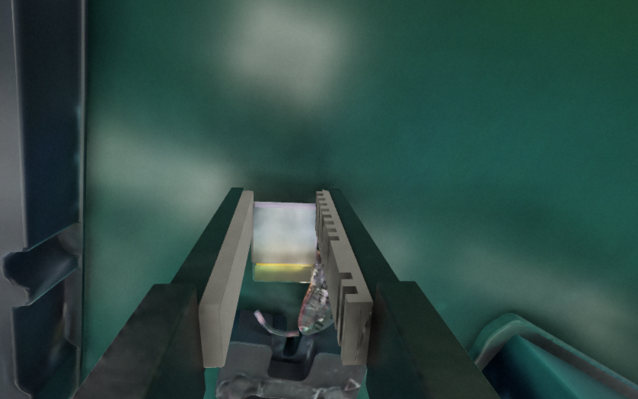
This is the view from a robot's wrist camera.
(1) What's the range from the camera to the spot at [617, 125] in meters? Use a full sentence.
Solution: From the lens, the spot at [617, 125] is about 0.11 m away.
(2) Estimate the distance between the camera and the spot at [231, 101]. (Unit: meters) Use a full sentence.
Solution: The camera is separated from the spot at [231, 101] by 0.10 m.
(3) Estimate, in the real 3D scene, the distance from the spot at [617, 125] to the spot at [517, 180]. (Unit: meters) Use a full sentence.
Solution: Taking depth into account, the spot at [617, 125] and the spot at [517, 180] are 0.04 m apart.
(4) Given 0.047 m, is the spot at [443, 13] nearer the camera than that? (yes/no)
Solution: No
